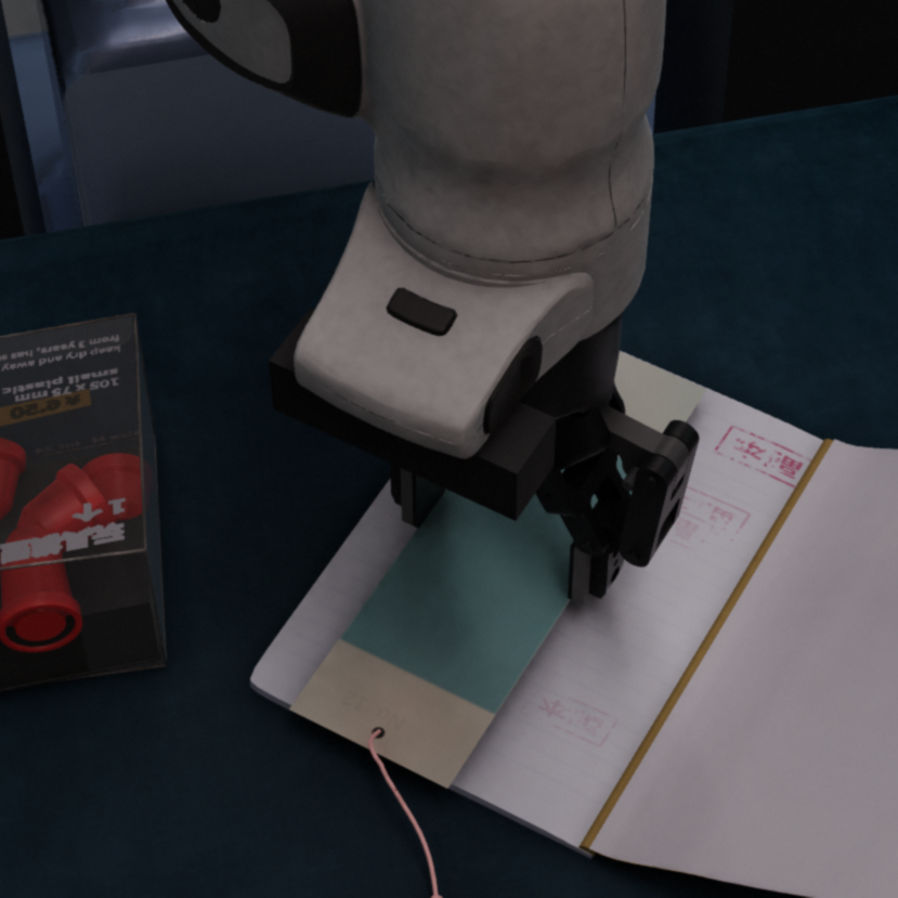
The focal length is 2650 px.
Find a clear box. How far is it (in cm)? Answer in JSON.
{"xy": [8, 442], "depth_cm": 95.7}
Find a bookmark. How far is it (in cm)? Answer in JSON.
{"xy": [464, 604], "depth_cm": 98.4}
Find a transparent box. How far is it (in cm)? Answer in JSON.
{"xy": [43, 635], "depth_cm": 95.6}
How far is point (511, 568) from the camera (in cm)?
99.5
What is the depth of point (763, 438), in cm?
105.0
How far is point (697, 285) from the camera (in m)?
1.11
